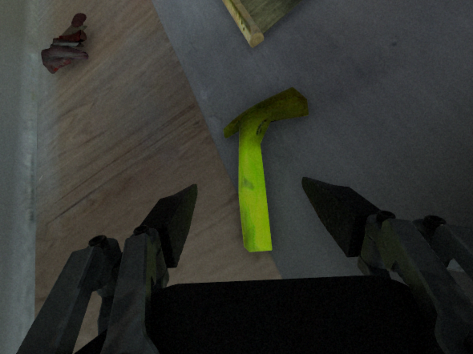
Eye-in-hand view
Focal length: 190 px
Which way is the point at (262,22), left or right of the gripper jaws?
Right.

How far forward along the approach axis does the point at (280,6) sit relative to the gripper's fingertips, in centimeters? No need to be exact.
14cm.

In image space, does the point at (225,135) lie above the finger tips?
Yes.

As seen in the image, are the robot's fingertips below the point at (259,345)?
No.

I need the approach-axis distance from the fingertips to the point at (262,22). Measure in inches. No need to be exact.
6in.

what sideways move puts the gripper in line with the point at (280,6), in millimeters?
42mm right.

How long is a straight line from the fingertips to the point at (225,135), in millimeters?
81mm.

